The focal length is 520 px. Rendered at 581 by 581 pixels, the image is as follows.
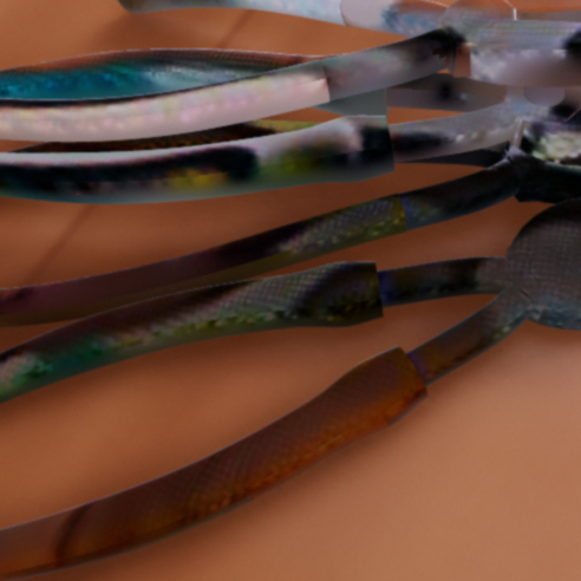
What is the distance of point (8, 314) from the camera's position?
135mm

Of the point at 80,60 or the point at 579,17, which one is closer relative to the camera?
the point at 579,17

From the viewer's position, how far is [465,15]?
11.5 cm

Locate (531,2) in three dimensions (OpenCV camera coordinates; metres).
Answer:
(0.056, -0.066, 0.114)

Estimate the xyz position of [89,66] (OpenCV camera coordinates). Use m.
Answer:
(-0.053, -0.060, 0.148)

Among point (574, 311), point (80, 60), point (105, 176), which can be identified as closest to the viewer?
point (574, 311)

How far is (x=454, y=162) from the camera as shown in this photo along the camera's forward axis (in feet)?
0.433

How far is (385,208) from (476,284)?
0.028 metres

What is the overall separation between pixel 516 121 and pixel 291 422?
0.083m

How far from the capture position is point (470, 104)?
4.81 inches

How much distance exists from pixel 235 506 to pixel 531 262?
81 millimetres

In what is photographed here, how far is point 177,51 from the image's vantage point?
0.143 m

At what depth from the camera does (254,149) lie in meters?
0.122

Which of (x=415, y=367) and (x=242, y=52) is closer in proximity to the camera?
(x=415, y=367)

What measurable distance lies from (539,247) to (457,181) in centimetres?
2.5

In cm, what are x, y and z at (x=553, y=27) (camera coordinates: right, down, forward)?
(5.7, -5.7, 10.7)

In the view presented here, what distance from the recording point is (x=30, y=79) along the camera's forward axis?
0.151 metres

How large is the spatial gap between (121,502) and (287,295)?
2.10 inches

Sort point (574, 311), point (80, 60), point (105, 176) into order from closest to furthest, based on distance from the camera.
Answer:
1. point (574, 311)
2. point (105, 176)
3. point (80, 60)

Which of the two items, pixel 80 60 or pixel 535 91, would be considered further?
pixel 80 60

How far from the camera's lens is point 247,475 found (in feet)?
0.345

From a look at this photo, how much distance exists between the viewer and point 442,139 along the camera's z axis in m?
0.116
